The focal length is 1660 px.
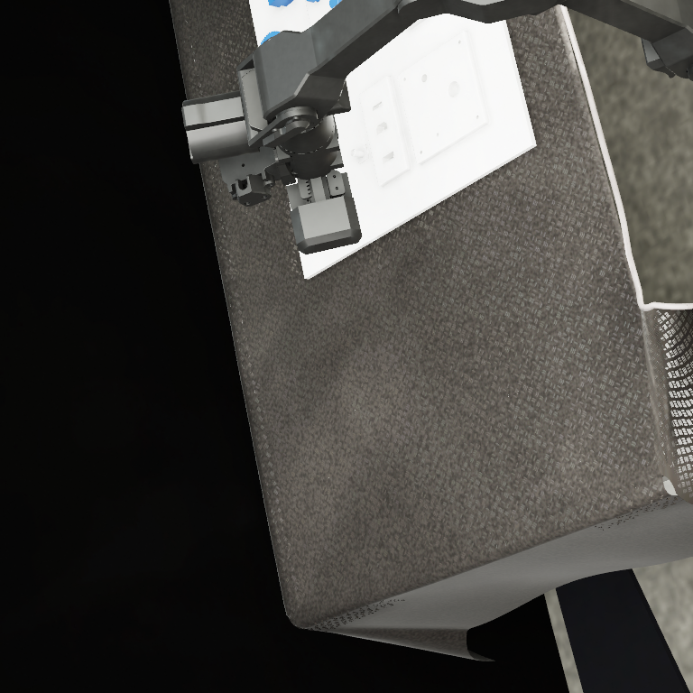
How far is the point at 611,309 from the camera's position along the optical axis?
1654 millimetres

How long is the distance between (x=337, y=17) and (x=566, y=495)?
591 mm

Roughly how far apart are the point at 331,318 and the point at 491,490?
326 mm

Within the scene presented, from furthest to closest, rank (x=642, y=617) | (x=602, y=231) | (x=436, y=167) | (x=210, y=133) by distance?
(x=642, y=617)
(x=436, y=167)
(x=602, y=231)
(x=210, y=133)

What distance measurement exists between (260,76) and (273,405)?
2.303 feet

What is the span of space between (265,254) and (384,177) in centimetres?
24.3

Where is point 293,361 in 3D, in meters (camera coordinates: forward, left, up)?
(2.018, 0.064, -0.018)

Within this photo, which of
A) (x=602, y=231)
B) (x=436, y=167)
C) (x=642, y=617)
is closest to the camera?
(x=602, y=231)

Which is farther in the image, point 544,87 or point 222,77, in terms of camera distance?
point 222,77

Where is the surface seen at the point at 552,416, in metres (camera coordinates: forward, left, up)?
(1.704, -0.211, -0.072)

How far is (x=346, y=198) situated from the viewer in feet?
5.095

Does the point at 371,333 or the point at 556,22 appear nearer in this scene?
the point at 556,22

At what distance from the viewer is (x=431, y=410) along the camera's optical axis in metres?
1.834

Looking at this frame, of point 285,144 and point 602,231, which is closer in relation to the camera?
point 285,144

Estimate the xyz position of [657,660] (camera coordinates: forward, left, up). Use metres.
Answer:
(2.554, -0.477, -0.483)

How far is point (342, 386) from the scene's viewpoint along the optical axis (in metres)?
1.948

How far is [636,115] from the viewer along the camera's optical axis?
8.680ft

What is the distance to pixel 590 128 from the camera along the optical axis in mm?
1685

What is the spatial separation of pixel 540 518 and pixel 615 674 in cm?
99.2

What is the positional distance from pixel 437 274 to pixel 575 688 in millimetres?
1092

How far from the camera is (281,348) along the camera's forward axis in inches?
80.14

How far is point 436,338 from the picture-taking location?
183.5cm

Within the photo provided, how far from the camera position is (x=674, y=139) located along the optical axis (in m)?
2.588
